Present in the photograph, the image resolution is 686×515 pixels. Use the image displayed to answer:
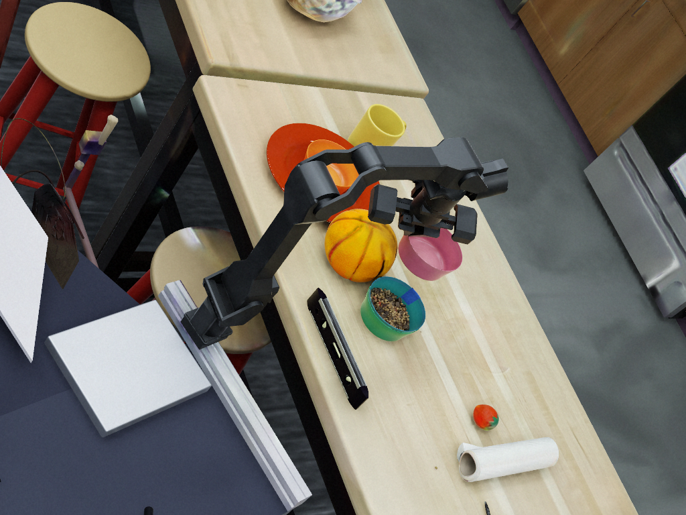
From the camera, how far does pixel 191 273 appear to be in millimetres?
2172

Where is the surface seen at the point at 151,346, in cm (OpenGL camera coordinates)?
(-31.4, -14.5, -169.7)

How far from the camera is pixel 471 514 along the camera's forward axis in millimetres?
1749

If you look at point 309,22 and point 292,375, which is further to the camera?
point 309,22

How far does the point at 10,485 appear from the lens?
1.458 metres

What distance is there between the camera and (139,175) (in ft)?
7.871

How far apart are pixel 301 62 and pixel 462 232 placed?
715mm

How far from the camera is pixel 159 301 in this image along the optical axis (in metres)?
2.098

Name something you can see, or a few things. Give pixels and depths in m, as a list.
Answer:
- red strawberry (480, 413): 1.861 m
- green bowl (417, 319): 1.913 m
- spirit level (347, 361): 1.758 m
- white paper towel roll (521, 461): 1.814 m
- orange pumpkin (374, 257): 1.879 m

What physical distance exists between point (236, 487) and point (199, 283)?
0.617m

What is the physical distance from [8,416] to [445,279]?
0.913 meters

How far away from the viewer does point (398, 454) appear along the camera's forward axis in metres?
1.747

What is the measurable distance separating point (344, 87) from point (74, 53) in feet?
2.051

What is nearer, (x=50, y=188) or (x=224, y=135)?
(x=50, y=188)

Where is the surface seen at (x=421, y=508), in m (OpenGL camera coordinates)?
(0.129, -0.411, -1.703)

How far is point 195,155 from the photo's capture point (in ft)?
10.975

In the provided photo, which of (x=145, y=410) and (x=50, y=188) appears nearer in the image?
(x=145, y=410)

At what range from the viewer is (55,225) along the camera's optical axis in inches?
69.04
